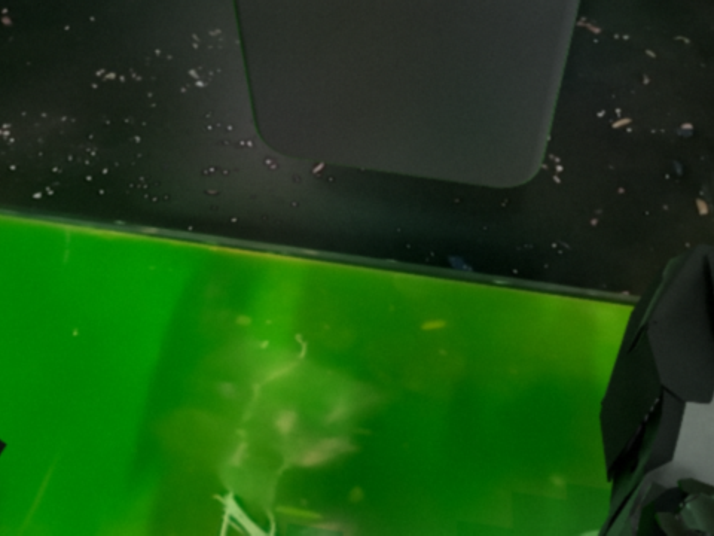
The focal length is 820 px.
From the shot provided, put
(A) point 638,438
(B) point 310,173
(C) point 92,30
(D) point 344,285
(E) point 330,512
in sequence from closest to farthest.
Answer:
(A) point 638,438, (E) point 330,512, (D) point 344,285, (B) point 310,173, (C) point 92,30

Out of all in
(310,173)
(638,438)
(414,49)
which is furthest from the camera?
(310,173)

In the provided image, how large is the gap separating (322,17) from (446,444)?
0.12 meters

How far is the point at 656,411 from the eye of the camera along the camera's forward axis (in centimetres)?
10.3

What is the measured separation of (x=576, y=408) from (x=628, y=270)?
7.3 cm

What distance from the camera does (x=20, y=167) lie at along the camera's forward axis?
30.5cm

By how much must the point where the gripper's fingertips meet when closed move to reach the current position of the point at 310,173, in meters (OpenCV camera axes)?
(-0.007, -0.030, 0.188)

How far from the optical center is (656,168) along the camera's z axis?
338mm

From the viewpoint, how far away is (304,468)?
0.746 feet

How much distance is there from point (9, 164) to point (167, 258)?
3.33 inches

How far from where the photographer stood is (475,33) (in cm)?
18.2

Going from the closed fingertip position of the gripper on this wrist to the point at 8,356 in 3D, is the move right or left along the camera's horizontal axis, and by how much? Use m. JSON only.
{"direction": "left", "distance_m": 0.094}

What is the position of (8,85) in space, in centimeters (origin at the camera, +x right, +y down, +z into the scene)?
(-14.6, -7.6, 33.6)

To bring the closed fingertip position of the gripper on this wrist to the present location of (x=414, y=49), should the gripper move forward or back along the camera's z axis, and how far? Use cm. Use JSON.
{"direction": "forward", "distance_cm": 6.0}

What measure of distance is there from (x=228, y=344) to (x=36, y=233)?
0.08 meters

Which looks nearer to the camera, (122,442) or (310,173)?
(122,442)

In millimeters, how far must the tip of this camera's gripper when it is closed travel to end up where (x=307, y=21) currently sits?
78

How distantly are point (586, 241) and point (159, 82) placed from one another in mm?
187

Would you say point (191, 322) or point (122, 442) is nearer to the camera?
point (122, 442)

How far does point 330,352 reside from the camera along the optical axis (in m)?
0.25

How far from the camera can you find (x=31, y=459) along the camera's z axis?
0.22 metres

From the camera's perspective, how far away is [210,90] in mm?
346

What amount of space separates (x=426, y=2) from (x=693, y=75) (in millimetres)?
251

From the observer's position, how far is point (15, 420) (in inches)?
8.98

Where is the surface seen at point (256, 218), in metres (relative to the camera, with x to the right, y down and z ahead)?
(-0.037, -0.018, 0.300)

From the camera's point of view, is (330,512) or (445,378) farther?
(445,378)

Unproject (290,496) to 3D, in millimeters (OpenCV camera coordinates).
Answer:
(-18, 62, 222)
